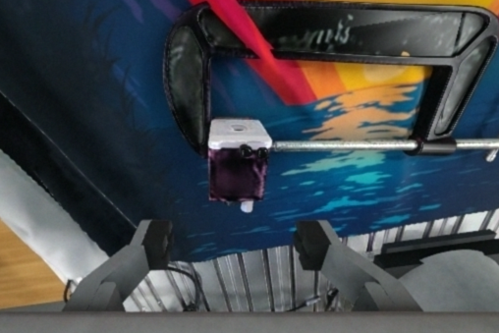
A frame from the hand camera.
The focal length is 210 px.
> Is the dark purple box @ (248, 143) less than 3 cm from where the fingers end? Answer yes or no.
no
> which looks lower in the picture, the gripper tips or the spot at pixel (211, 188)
the gripper tips
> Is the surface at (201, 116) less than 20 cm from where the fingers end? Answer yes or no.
yes
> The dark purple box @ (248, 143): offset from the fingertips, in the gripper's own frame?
right: 1.2 cm, up: 2.9 cm, forward: 4.6 cm
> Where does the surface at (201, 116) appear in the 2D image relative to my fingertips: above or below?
above
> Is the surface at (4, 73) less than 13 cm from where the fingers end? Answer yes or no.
no
